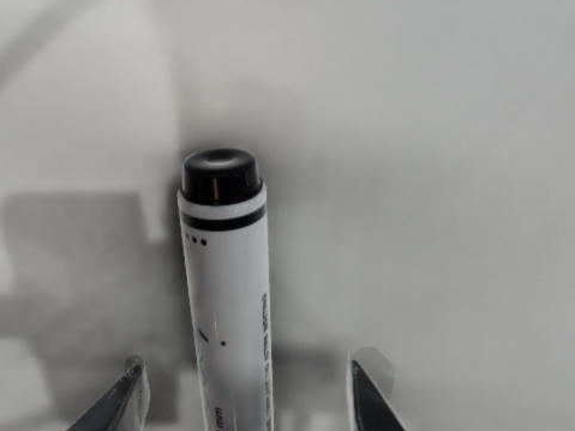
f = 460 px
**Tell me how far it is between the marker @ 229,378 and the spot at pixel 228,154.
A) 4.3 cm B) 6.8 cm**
A

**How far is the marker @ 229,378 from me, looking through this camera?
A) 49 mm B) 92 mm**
B

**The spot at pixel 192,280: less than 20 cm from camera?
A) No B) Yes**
B

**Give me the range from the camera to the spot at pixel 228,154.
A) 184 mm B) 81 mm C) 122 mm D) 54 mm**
B

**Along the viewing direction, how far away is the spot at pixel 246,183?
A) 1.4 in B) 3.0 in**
B

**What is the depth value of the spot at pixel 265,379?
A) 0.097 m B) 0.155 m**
A

